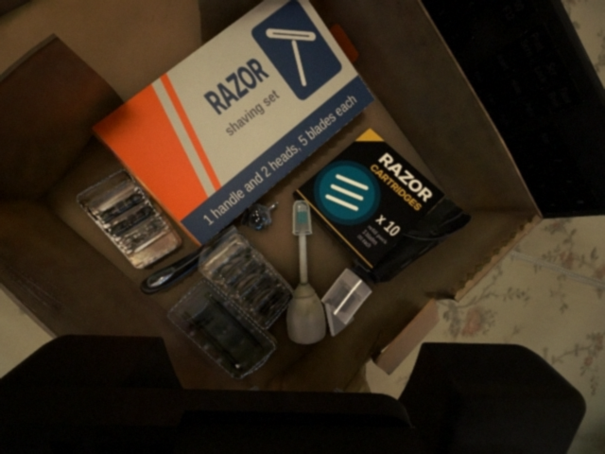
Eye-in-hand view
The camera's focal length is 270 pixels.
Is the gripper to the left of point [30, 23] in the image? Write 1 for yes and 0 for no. 0
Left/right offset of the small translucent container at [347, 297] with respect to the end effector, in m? About 0.04 metres right.
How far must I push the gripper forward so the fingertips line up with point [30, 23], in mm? About 129 millimetres along the axis.
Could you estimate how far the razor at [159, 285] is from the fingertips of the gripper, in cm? That's about 14 centimetres.
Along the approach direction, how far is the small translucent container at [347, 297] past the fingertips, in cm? About 10 centimetres along the axis.
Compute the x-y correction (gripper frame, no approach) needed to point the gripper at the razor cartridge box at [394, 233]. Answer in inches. You'd move 3 inches right and 2 inches up.
